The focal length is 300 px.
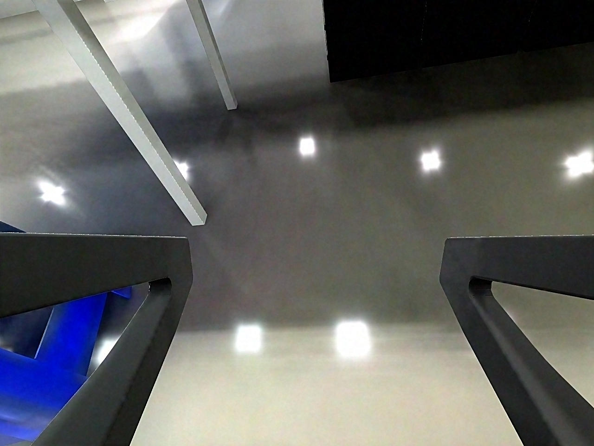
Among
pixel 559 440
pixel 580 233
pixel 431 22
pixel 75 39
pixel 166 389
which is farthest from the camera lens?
pixel 431 22

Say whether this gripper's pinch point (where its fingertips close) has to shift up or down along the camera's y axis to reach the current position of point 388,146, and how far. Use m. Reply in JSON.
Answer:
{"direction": "up", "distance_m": 0.261}

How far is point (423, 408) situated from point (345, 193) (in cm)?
54.2

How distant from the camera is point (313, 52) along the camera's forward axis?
1.515 m

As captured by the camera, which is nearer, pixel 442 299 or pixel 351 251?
pixel 442 299

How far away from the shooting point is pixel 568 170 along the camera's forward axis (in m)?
0.786

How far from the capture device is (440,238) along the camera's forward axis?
0.724 m

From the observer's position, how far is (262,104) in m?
1.274

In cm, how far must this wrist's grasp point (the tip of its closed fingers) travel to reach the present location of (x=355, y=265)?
65.0

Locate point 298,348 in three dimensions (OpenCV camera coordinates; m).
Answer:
(0.002, 0.261, 0.620)

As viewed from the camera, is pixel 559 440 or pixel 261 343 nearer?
pixel 559 440

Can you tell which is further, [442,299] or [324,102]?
[324,102]

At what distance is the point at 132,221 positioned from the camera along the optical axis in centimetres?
95.2

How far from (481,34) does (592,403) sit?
48.01 inches

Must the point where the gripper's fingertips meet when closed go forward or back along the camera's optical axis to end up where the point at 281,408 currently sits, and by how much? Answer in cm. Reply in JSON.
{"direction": "forward", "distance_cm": 46.9}

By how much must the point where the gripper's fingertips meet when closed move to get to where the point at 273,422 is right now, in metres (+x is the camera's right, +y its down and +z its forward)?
(-0.049, 0.355, 0.457)

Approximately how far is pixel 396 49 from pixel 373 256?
3.011ft

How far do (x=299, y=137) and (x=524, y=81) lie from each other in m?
0.826

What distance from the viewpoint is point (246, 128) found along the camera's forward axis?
1.178 m

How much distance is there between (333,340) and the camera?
2.027ft

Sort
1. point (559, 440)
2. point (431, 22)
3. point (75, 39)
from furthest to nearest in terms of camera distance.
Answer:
point (431, 22) → point (75, 39) → point (559, 440)

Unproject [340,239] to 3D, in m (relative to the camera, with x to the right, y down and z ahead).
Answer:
(0.114, 0.043, 0.772)

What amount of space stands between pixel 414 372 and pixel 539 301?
0.977 ft

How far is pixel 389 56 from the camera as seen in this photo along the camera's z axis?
1203 mm

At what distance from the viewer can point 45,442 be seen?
0.051 metres

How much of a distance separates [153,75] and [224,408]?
1762mm

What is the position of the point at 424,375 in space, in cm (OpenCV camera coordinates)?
(23.6, 28.2, 55.2)
